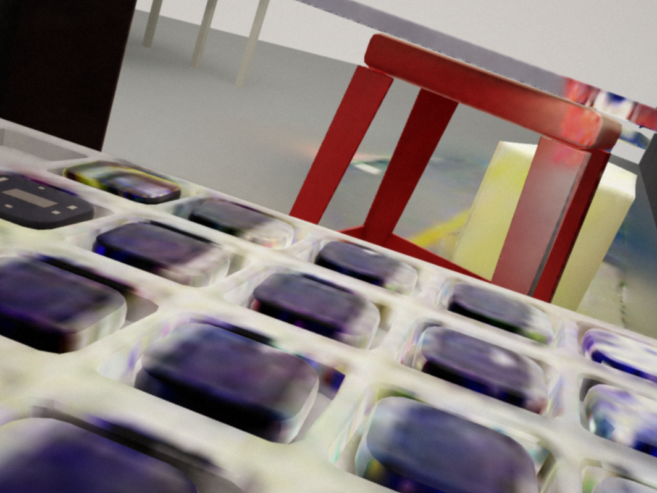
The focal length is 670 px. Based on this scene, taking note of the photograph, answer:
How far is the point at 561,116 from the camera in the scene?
2.475 feet

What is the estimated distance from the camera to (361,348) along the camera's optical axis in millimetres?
222

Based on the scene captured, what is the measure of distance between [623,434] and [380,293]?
99 millimetres

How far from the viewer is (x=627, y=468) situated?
0.188 metres

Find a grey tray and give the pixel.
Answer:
(569,88)

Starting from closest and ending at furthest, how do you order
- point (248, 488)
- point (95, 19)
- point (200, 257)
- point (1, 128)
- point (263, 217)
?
point (248, 488)
point (200, 257)
point (263, 217)
point (1, 128)
point (95, 19)

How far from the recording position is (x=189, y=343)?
18.2cm

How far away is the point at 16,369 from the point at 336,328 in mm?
101

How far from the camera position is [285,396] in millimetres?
170

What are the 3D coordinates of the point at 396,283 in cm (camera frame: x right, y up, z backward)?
(2.8, -1.5, -28.1)

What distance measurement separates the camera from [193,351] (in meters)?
0.179

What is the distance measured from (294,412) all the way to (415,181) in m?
1.022

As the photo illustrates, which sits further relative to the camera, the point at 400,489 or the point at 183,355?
the point at 183,355

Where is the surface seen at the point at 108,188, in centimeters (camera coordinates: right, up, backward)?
(-9.7, 2.6, -29.6)

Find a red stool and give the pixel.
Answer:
[534, 246]

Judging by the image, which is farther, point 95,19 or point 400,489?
point 95,19

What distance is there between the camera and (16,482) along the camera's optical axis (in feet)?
0.383

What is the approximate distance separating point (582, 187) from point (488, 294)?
0.774m

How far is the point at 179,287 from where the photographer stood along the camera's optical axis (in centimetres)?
21.8
